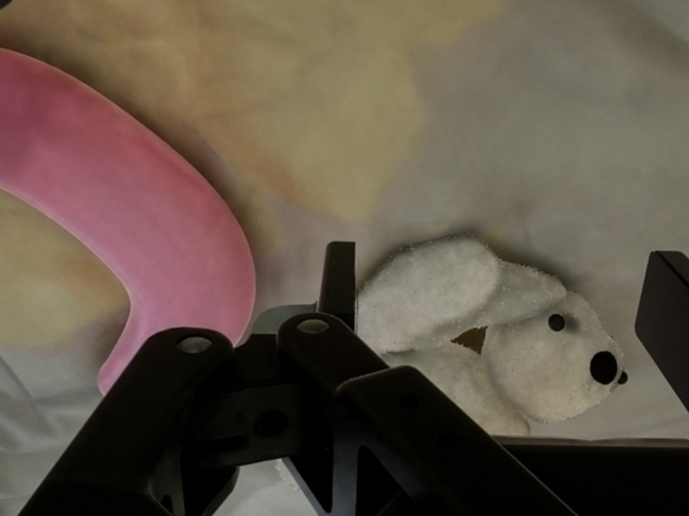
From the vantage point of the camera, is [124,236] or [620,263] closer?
[124,236]

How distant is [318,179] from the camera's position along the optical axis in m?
0.298

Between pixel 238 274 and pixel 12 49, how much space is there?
0.400ft

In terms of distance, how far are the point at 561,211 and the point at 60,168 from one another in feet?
0.679

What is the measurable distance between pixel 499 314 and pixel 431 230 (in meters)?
0.050

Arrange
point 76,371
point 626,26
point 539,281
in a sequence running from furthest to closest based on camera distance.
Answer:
point 76,371
point 539,281
point 626,26

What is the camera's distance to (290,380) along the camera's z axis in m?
0.115

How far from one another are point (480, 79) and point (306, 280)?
12.2cm

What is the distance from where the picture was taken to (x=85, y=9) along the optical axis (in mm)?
266

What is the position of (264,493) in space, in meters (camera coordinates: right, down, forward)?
(-0.051, 0.150, 0.462)

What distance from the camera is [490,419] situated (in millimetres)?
328

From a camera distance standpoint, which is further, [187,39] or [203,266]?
[203,266]

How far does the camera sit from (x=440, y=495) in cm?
7.9

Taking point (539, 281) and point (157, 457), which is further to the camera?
point (539, 281)

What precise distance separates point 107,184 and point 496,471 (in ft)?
0.720

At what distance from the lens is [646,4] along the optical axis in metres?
0.248

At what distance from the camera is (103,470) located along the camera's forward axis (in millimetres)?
87

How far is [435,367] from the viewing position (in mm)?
332

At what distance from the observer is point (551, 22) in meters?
0.259

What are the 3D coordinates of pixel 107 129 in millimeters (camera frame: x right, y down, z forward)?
(-86, -46, 268)

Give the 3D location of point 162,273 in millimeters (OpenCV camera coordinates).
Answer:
(-72, 6, 294)

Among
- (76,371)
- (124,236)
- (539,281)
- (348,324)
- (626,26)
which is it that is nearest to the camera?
(348,324)

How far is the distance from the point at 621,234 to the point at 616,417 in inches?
4.95
